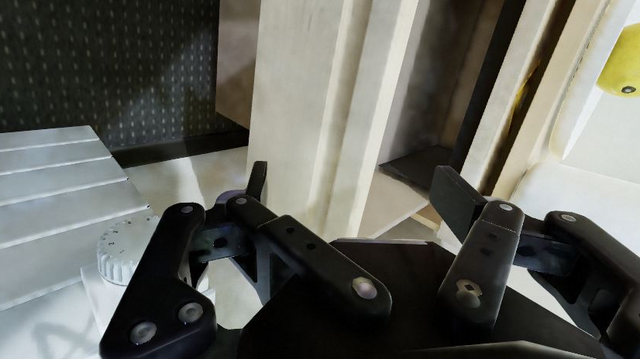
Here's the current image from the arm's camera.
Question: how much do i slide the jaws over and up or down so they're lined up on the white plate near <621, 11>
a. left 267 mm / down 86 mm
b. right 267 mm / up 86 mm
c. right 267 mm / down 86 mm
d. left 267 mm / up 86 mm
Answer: b

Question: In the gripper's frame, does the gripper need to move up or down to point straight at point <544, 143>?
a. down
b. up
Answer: a

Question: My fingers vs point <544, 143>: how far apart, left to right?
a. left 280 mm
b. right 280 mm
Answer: b

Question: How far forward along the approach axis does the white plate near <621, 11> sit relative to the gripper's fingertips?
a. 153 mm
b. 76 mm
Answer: a

